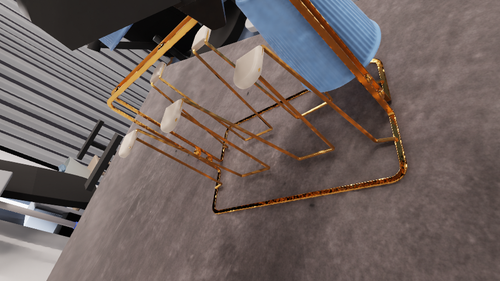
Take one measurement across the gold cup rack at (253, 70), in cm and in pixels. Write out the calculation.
Real span ≈ 19.9 cm
Opposite edges: (172, 30), (335, 193)
Span in the image = √((335 - 172)² + (193 - 30)²) = 231 px
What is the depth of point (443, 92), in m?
0.224
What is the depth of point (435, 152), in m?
0.208
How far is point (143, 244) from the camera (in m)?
0.457
